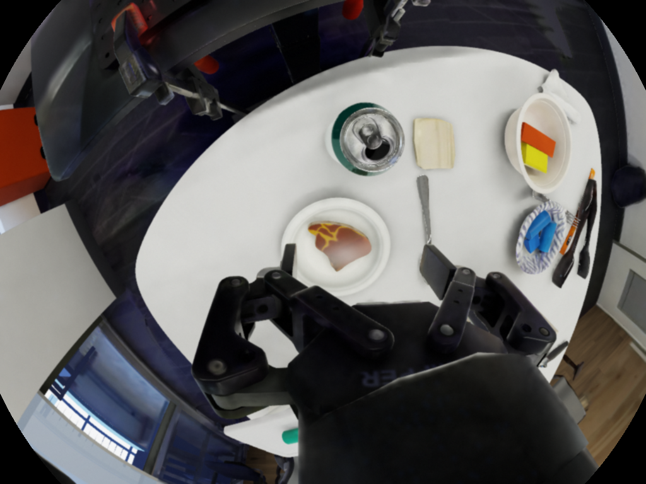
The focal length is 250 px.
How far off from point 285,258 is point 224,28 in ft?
0.573

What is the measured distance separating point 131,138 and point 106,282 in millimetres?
897

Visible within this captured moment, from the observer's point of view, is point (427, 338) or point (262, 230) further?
point (262, 230)

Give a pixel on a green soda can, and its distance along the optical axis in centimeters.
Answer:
[359,144], 18.7 centimeters

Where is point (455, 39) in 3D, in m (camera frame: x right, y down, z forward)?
(0.637, -0.973, 0.771)

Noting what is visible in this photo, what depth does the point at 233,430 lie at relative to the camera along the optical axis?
36.4cm

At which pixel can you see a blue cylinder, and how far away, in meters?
(545, 236), 0.333 meters

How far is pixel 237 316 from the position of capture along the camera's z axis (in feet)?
0.286

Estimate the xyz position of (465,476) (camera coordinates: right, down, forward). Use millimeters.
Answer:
(21, 35, 20)

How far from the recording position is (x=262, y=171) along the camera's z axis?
0.306 meters

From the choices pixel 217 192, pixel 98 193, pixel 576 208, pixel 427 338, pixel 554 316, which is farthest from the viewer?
pixel 98 193

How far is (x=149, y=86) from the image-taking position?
0.103m

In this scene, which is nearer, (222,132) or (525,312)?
(525,312)

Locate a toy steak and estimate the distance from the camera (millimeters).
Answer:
[350, 239], 333 millimeters

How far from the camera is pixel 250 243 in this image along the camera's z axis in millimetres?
346

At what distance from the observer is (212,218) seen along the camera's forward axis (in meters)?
0.328

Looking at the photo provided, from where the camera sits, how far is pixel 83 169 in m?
0.924

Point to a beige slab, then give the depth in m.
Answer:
(433,135), 0.285 m

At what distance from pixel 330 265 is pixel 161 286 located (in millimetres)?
307

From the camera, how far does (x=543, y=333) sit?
0.067 metres

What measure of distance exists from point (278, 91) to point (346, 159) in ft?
3.006
